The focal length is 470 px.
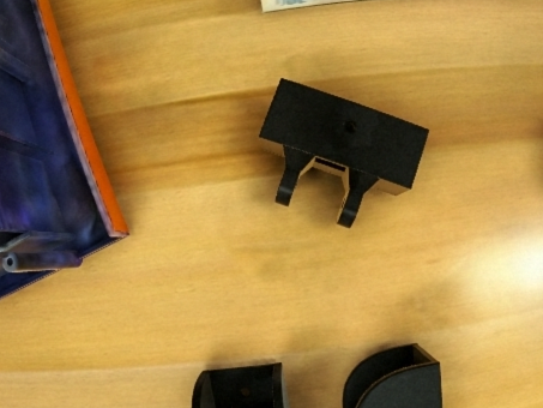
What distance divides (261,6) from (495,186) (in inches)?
6.64

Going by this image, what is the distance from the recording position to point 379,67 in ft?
0.83

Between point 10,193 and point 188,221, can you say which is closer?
point 10,193

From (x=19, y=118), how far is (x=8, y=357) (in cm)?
14.5

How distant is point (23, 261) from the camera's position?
0.19 meters

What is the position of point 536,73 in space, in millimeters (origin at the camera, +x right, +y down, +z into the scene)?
(161, -81, 250)

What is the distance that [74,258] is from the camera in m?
0.24

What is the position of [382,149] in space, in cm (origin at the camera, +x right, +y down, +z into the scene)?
(5.2, -2.6, 21.6)

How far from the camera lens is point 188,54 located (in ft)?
0.85

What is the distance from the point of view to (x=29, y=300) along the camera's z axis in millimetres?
254

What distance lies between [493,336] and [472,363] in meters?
0.02

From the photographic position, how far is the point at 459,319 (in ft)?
0.79

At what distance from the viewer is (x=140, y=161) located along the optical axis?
0.26 meters

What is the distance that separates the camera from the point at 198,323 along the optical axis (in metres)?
0.25

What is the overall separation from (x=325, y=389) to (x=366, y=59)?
0.607 ft

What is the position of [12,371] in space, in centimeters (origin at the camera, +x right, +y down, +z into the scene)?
(-16.3, 10.2, 25.1)

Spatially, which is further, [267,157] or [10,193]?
[267,157]

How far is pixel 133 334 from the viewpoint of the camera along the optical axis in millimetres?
249

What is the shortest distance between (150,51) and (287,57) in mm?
80

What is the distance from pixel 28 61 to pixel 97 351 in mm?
181
